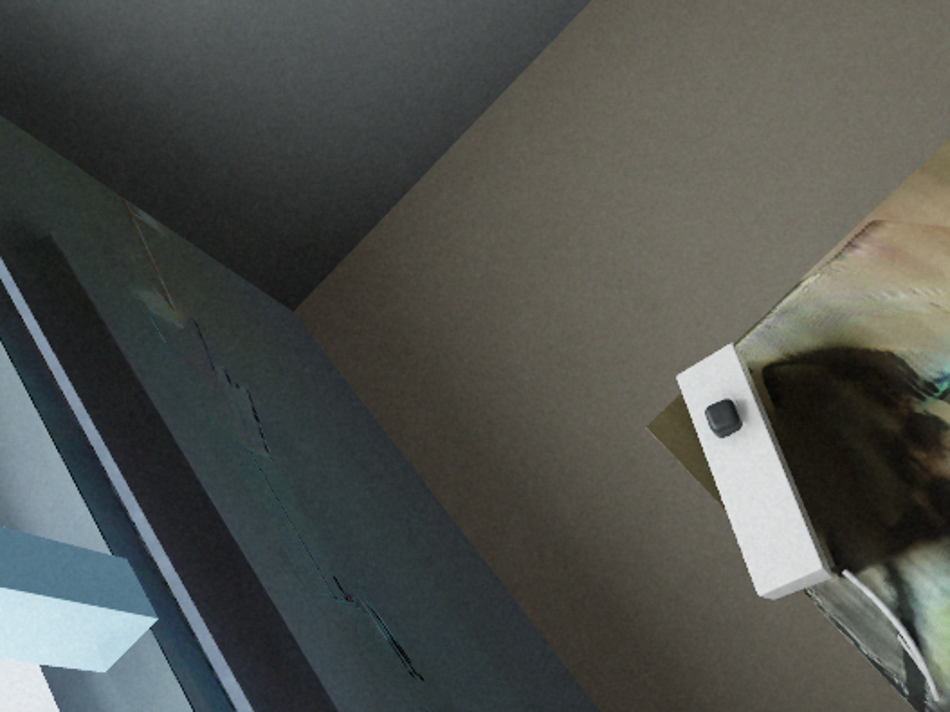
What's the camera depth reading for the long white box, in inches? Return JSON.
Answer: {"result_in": 30.3}
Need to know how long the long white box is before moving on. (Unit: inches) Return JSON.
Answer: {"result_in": 7.9}
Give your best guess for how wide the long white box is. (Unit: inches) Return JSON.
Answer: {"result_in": 2.1}
